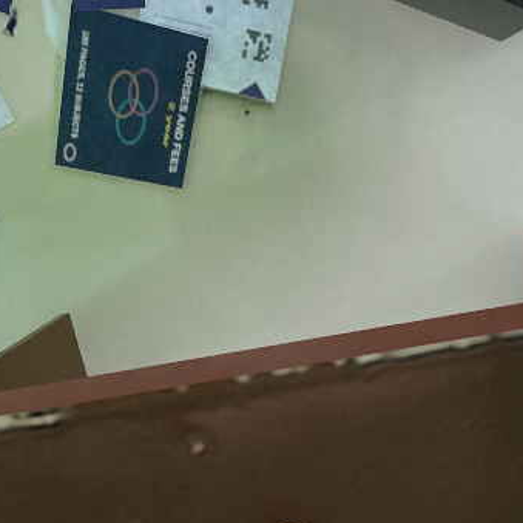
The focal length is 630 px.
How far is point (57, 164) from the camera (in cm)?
115.7
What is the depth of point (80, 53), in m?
1.107
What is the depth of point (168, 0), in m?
1.078
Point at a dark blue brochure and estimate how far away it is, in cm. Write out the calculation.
Pixel: (153, 82)
Edge pixels: (112, 175), (140, 21)
Apparent span = √((140 − 112)² + (175 − 21)²) = 157 px
Real span ≈ 26.8 cm
Depth = focal length × real span / apparent span = 630 × 26.8 / 157 = 107.5 cm
